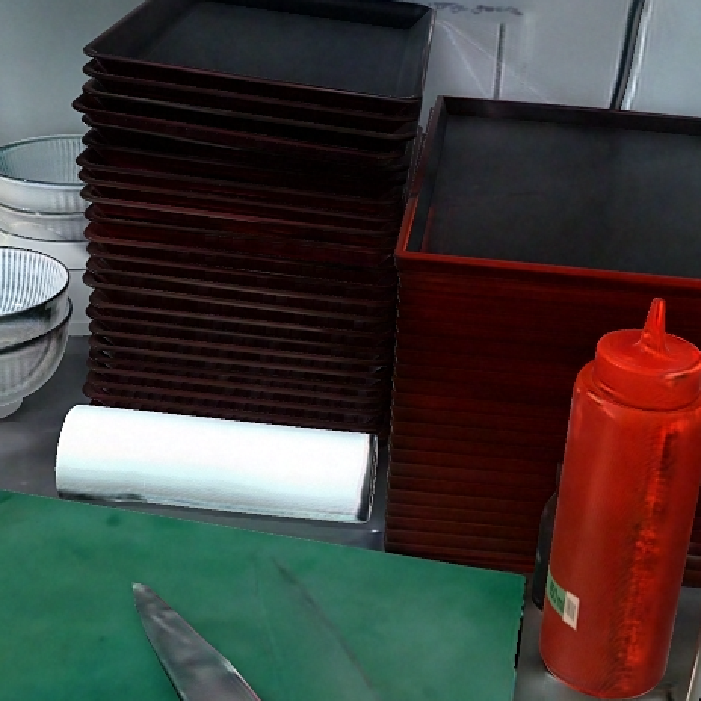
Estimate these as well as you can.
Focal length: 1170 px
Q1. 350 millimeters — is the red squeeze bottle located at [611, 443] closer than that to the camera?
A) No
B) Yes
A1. A

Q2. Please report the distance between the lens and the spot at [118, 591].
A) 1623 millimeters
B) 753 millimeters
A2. B

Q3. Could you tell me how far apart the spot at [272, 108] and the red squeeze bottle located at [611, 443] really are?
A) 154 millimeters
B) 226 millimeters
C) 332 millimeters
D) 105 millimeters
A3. C

